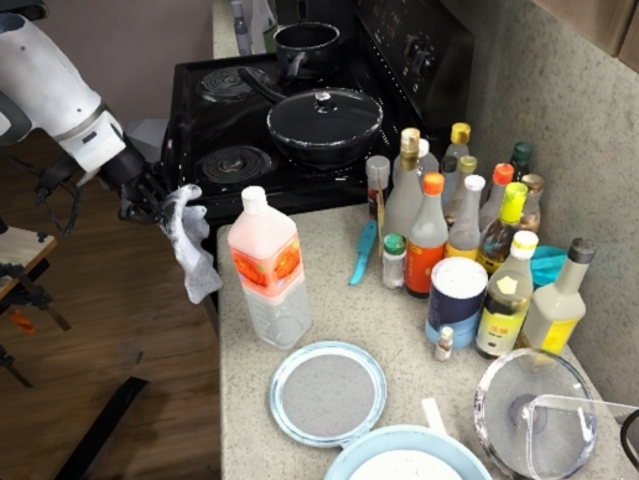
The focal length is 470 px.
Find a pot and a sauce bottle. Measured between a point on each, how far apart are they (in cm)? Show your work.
Pot: pixel (299, 52), depth: about 133.4 cm
Sauce bottle: pixel (495, 334), depth: about 74.1 cm
Offset in the image plane: about 83.8 cm
Depth offset = 133.4 - 74.1 = 59.3 cm
Total distance = sqrt(offset in the image plane^2 + depth offset^2) = sqrt(83.8^2 + 59.3^2) = 102.7 cm
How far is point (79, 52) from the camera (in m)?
2.116
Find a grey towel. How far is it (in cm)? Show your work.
Position in the image: (181, 241)
Edge pixels: (176, 191), (204, 297)
Apparent size = sqrt((204 - 176)^2 + (297 - 191)^2) = 110 px
True size: about 19.0 cm
Depth = focal length * true size / apparent size = 470 * 19.0 / 110 = 81.2 cm
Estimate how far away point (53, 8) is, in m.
1.977
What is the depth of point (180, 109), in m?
1.292
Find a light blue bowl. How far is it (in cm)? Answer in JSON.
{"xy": [469, 465], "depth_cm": 59.9}
